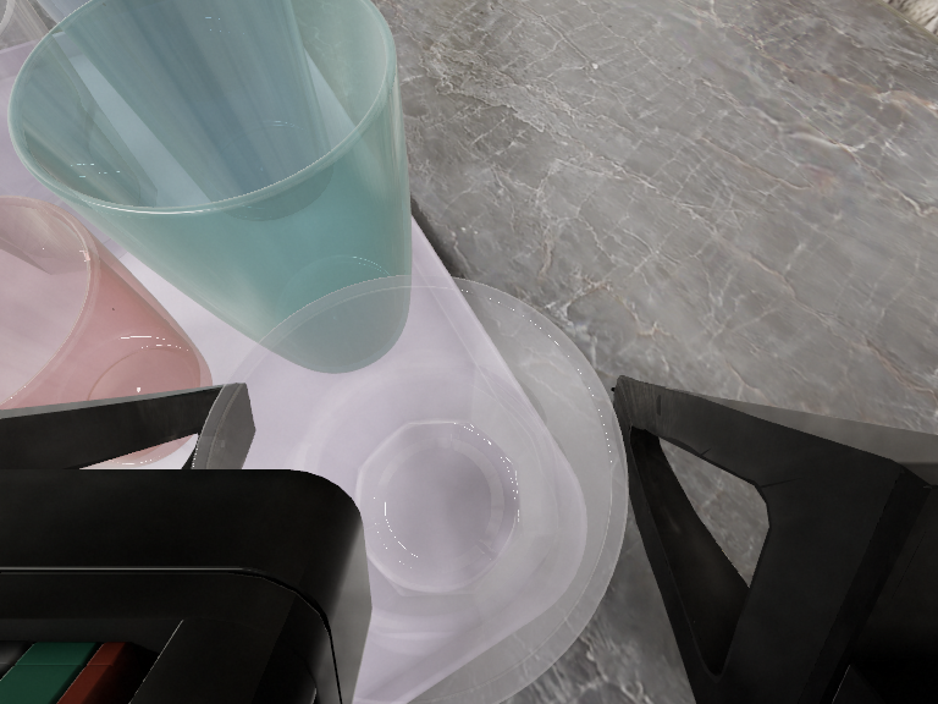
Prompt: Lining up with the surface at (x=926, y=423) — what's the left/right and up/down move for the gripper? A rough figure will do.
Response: Right: 20 cm; down: 4 cm.

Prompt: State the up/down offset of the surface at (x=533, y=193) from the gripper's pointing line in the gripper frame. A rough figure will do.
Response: Up: 5 cm.

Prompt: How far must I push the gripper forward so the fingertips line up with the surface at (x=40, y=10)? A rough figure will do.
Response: Approximately 25 cm.

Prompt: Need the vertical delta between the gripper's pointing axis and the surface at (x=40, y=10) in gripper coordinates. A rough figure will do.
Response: Up: 16 cm.

